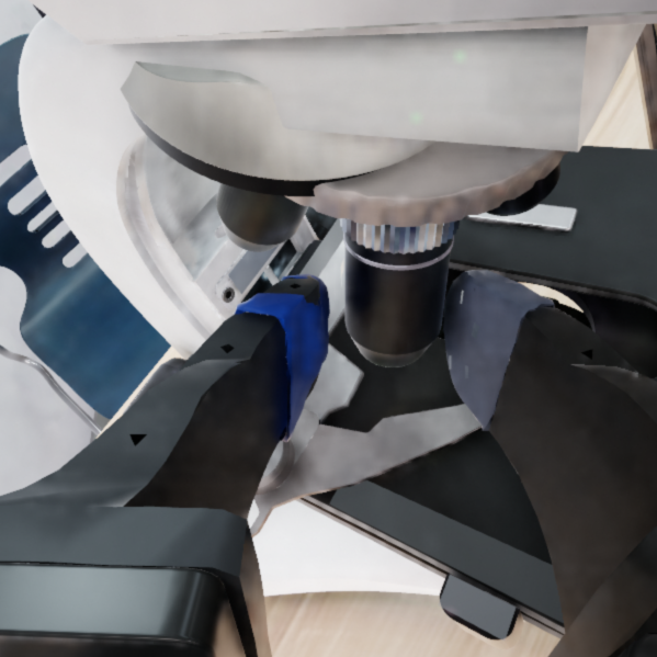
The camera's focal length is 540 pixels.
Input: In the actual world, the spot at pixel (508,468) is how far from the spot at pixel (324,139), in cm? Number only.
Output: 8.7
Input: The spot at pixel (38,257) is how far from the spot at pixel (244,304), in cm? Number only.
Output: 113.9
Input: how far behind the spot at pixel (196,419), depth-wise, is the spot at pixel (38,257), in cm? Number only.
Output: 100.6
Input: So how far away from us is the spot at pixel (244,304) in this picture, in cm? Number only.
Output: 9.1
